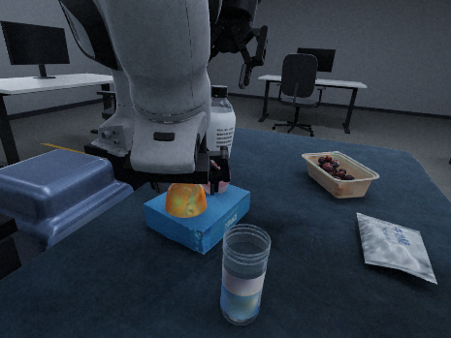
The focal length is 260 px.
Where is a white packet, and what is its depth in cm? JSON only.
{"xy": [375, 241], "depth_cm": 45.1}
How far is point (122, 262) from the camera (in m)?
0.410
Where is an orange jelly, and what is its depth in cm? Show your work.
Position in the image: (179, 201)
Edge pixels: (164, 200), (205, 200)
Apparent span = 205 - 164 = 41 px
Physical span ≈ 7.0 cm
Distance from the camera = focal length · physical span / apparent span = 260 · 7.0 / 41 = 44.4 cm
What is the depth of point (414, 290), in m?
0.392
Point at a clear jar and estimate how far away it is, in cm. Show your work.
Position in the image: (255, 241)
Edge pixels: (243, 325), (247, 223)
Apparent span = √((247 - 243)² + (325 - 223)²) = 102 px
Physical span ≈ 12.2 cm
Distance from the camera = focal length · physical span / apparent span = 260 · 12.2 / 102 = 31.1 cm
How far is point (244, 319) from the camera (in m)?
0.317
